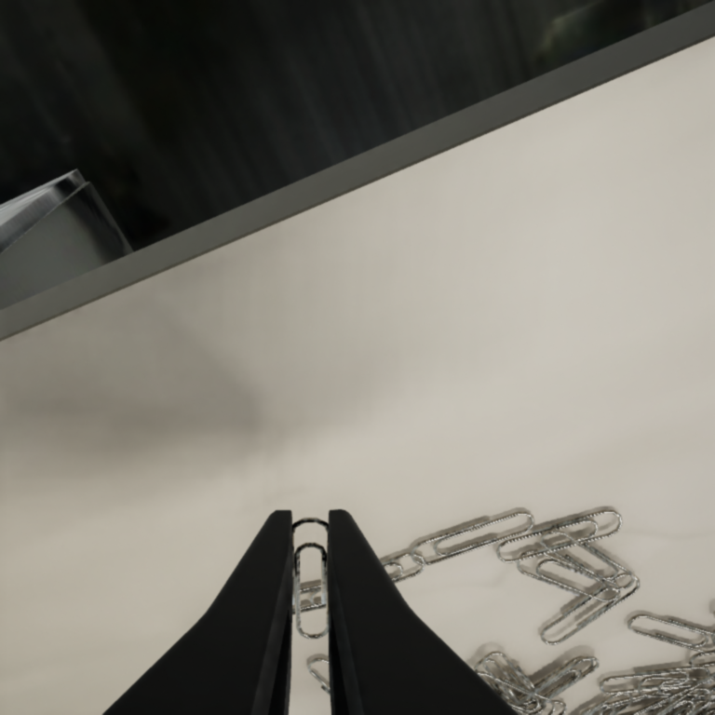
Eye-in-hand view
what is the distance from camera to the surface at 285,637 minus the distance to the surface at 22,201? Approx. -623 millimetres
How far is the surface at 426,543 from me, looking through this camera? Approx. 146 millimetres
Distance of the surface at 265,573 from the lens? Approx. 83 millimetres
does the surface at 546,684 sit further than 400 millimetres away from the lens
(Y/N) N
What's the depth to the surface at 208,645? Approx. 66 millimetres
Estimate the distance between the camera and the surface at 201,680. Approx. 60 millimetres
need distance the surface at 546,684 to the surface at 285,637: Approx. 102 millimetres
